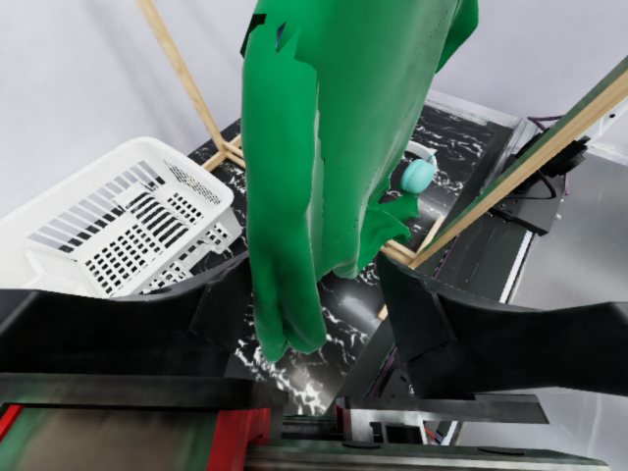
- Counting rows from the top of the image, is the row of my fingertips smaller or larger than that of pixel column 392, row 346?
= smaller
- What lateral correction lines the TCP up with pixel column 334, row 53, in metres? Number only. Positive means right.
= 0.004
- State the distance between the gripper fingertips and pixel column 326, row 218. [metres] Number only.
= 0.024
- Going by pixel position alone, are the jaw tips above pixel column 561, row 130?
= no
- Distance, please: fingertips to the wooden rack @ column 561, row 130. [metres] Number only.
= 0.203
